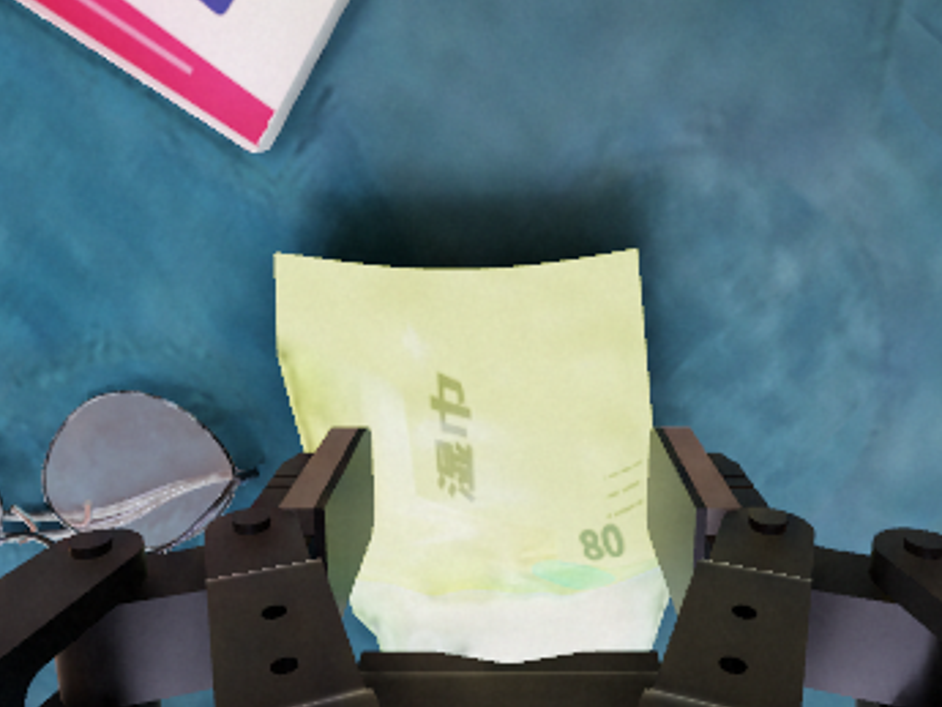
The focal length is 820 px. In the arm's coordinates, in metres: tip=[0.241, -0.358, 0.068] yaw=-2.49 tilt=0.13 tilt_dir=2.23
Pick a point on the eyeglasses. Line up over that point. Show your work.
Eyeglasses: pixel (113, 462)
Spot straight below the gripper: (511, 338)
Error right in the picture ≈ -0.122 m
Error up in the picture ≈ -0.048 m
Picture right, in the arm's axes = (cos(yaw), sin(yaw)) = (cos(-2.49), sin(-2.49)) = (-0.795, -0.606)
Picture up, in the arm's axes = (-sin(yaw), cos(yaw)) = (0.606, -0.795)
Move = error right × picture right + error up × picture up = -0.122 × (-0.795, -0.606) + (-0.048) × (0.606, -0.795) = (0.068, 0.112) m
Goal = tip + move = (0.241, -0.358) + (0.068, 0.112) = (0.309, -0.246) m
Distance to move = √(0.068² + 0.112²) = 0.131 m
Lined up to begin with (within 0.02 m)? 0.131 ≥ 0.02, so no
